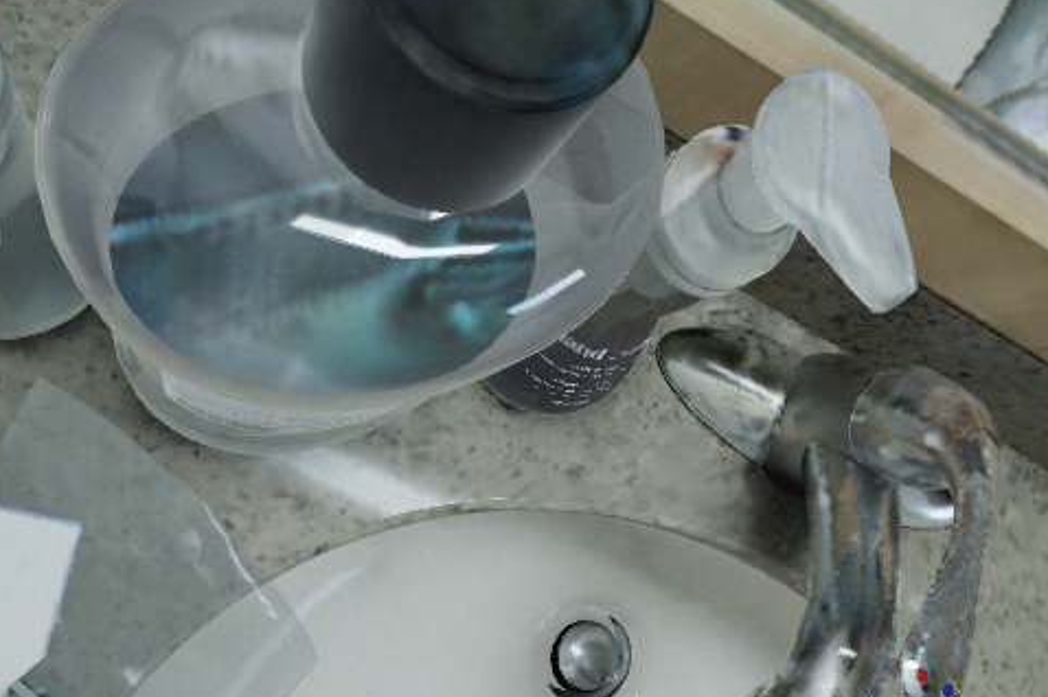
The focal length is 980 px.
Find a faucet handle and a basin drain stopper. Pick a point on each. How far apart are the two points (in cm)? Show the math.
Faucet handle: at (928, 437), depth ≈ 33.6 cm
Basin drain stopper: at (586, 638), depth ≈ 53.2 cm
Offset in the image plane ≈ 16.5 cm
Depth offset = 53.2 - 33.6 = 19.6 cm
Total distance = sqrt(offset in the image plane^2 + depth offset^2) = sqrt(16.5^2 + 19.6^2) = 25.6 cm
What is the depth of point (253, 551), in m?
0.350
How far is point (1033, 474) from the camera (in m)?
0.471
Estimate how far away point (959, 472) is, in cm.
32.2
